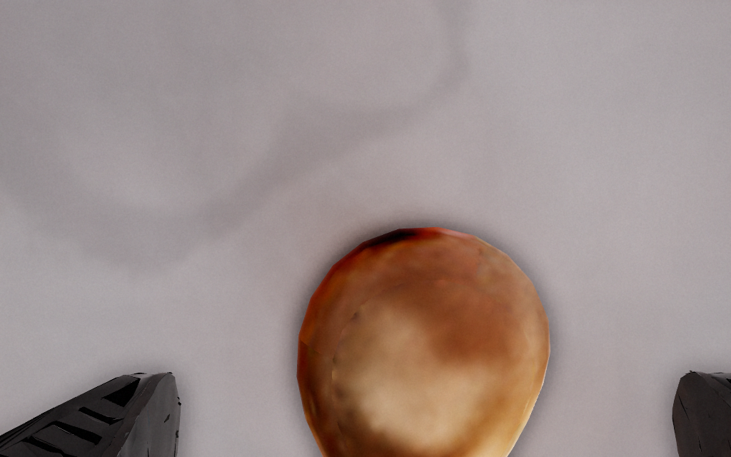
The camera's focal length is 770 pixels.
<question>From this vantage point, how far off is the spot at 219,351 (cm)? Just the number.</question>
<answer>11.0</answer>
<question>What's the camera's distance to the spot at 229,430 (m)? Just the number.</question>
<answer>0.110</answer>
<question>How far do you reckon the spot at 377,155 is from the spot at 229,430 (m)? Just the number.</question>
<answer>0.045</answer>
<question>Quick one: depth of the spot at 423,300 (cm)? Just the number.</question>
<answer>9.0</answer>
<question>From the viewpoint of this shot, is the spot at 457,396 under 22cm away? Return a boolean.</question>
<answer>True</answer>
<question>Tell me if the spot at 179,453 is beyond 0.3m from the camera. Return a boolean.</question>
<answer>False</answer>
